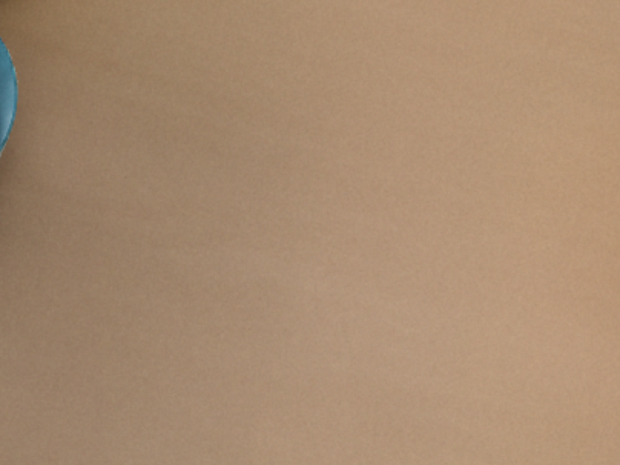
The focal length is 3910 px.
What's the distance to the spot at (37, 14) from the camera position? Round it. Say it as you would aloud.
Answer: One hundred thirty-four centimetres.
Depth estimate for the spot at (533, 269), please. Round it. Say it as you would aloud.
Answer: One hundred thirty-three centimetres.
From where this photo was taken, how far away is the spot at (456, 366)? Round it. Say it as you would aloud.
Answer: One hundred thirty-one centimetres.
Judging from the image, how far is the spot at (37, 14) from the spot at (54, 217)? Round it. Say it as you would aloud.
Answer: Seven centimetres.
Measure the spot at (456, 366) to the spot at (533, 269), straight line. Round it. Say it as you would aloud.
Answer: Four centimetres.
